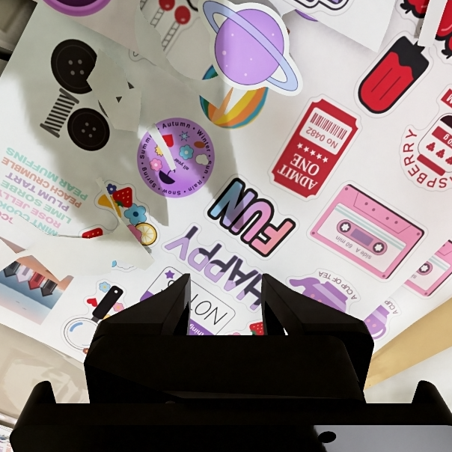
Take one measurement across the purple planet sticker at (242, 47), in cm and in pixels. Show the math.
Physical size ≈ 3.3 cm
Edges: (210, 57), (288, 33)
Size in pixels = √((288 - 210)² + (57 - 33)²) = 82 px
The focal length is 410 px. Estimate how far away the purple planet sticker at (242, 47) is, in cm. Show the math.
Distance from the camera = focal length · physical size / size in pixels = 410 · 3.3 / 82 = 16.5 cm
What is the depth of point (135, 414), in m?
0.09
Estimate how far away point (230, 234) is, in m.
0.21
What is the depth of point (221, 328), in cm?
23.4
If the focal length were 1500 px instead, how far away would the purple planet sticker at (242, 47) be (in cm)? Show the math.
Distance from the camera = focal length · physical size / size in pixels = 1500 · 3.3 / 82 = 60.4 cm
